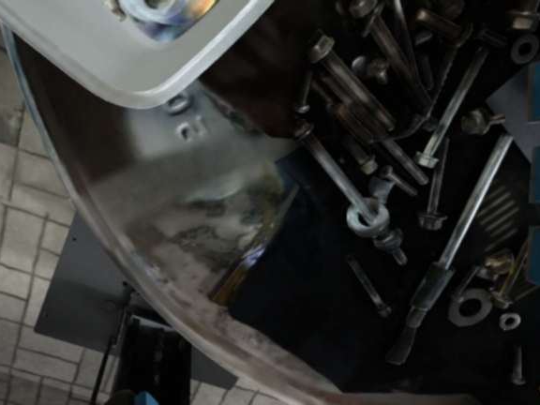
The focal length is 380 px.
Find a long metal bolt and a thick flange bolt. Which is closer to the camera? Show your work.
Long metal bolt: at (380, 222), depth ≈ 20.1 cm
Thick flange bolt: at (313, 47), depth ≈ 16.5 cm
Comparison: 16.5 < 20.1
Closer to the camera: thick flange bolt
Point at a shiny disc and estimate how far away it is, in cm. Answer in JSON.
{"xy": [199, 9], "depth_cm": 15.9}
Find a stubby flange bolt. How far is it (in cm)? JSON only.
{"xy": [481, 125], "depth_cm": 18.4}
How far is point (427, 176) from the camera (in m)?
0.21
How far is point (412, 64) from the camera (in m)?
0.17
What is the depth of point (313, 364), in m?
0.25
